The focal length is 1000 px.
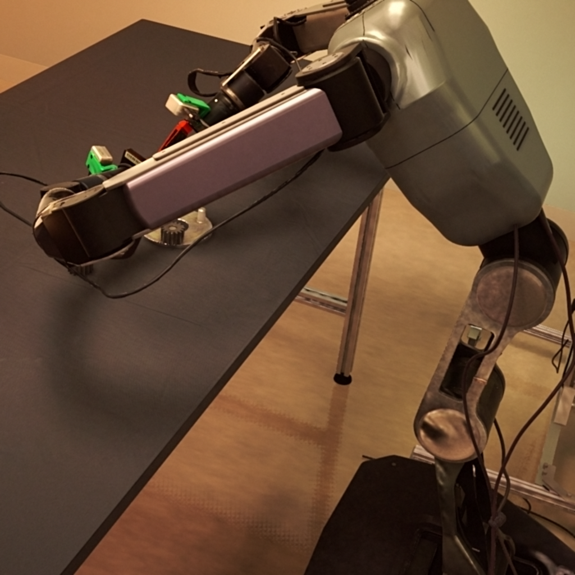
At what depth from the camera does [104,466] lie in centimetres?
132.4

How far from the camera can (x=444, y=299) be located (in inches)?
134.23

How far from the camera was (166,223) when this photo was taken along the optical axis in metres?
1.271

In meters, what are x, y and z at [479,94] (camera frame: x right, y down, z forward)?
(0.274, -0.276, 1.426)

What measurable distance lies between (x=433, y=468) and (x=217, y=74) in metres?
1.033

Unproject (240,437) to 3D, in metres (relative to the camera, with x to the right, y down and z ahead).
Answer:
(-0.129, 0.409, 2.722)

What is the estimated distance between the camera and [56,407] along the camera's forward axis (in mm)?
1411

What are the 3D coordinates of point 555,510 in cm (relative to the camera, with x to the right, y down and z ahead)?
(69.9, 58.3, 261.3)

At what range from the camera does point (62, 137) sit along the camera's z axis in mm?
2125

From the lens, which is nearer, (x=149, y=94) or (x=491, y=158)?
(x=491, y=158)

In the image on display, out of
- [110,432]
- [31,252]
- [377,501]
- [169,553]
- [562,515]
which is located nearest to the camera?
[110,432]

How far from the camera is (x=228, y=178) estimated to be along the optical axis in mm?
1266

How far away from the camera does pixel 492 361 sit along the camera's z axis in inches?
63.39

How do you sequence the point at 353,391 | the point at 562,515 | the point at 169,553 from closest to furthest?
the point at 169,553 → the point at 562,515 → the point at 353,391

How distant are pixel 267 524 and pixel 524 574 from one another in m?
0.690

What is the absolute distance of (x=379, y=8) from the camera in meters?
1.370

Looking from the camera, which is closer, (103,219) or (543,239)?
(103,219)

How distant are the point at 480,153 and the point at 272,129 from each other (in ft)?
1.043

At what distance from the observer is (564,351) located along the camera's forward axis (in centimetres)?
322.4

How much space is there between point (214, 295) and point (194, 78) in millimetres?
383

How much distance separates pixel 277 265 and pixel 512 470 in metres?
1.256

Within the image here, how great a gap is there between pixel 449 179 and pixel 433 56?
17.6 cm
